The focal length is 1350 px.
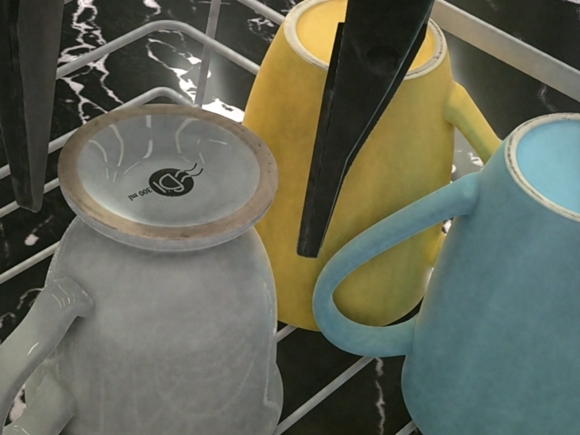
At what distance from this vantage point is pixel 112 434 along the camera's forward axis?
41.8 cm

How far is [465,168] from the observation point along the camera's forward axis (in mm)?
614

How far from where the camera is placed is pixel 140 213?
1.298ft

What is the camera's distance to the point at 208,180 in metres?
0.411

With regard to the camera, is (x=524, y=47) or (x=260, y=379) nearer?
(x=260, y=379)

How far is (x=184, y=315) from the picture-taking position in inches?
15.64

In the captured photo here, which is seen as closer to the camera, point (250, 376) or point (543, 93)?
point (250, 376)

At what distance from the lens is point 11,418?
48.0cm

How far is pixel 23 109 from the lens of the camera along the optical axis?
377mm

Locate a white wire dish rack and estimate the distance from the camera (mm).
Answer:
(502, 51), 485 mm

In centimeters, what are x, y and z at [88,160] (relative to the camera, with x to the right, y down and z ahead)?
(-6.0, -1.7, 40.2)

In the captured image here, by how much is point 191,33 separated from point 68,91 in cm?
8.1

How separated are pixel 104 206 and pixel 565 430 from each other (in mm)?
163

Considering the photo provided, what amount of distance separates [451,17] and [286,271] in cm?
11.1

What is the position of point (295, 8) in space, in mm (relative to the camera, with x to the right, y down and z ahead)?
(2, -72, 464)

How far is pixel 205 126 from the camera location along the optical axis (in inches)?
16.54

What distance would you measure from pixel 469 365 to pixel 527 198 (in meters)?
0.062

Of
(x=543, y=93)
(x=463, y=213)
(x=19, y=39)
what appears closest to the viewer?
(x=19, y=39)
